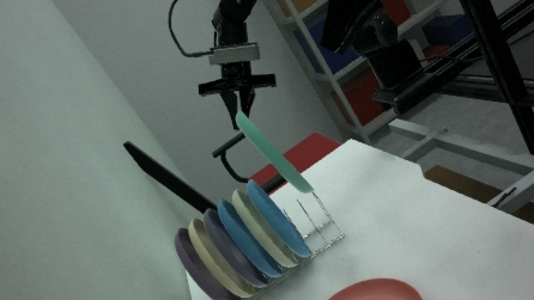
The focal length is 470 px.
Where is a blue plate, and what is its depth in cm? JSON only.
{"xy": [261, 201], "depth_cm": 88.3}
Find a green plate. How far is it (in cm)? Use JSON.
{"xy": [255, 136], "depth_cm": 76.6}
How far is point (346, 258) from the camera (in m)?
0.89
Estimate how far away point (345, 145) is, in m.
1.34
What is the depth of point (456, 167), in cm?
230.7
